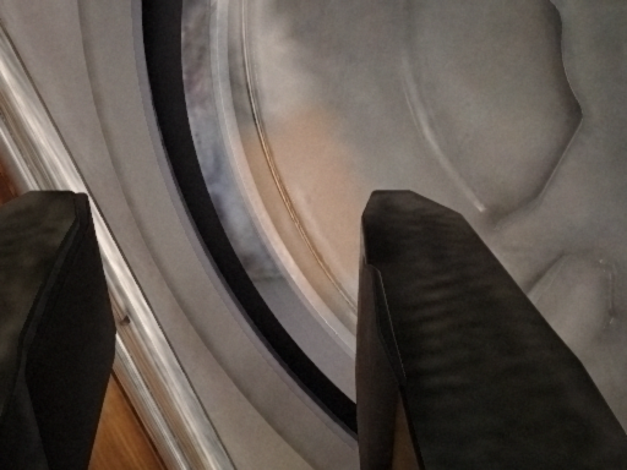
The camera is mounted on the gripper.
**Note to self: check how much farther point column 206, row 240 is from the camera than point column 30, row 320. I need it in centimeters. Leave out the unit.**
16.1

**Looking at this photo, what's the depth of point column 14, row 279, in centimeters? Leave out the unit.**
6.5

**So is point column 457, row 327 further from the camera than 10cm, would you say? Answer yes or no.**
No

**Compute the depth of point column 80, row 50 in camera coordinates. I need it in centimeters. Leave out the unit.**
22.8

